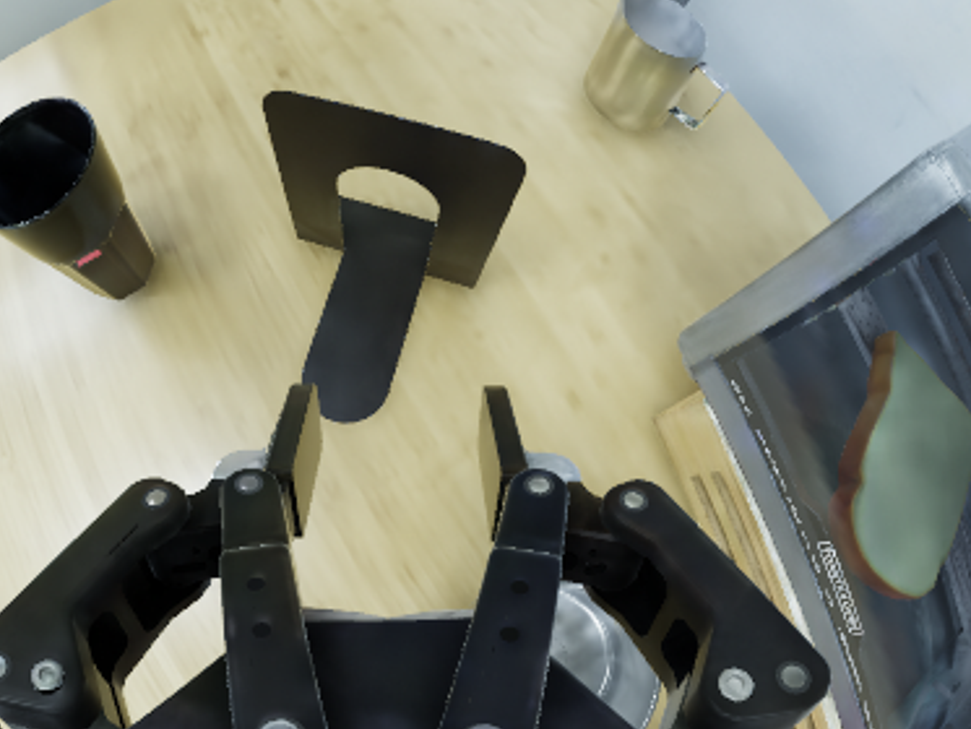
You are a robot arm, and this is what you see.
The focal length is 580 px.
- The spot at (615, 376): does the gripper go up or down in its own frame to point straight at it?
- down
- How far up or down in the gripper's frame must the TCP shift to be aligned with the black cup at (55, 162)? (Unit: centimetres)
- up by 4.7cm
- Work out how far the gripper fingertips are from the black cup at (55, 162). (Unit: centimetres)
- 26.5cm
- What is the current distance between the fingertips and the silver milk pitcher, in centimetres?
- 32.3cm
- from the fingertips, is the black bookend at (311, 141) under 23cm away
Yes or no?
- yes
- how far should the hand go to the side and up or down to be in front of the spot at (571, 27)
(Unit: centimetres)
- right by 14.4cm, up by 12.4cm
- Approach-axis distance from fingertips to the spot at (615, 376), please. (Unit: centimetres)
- 17.4cm
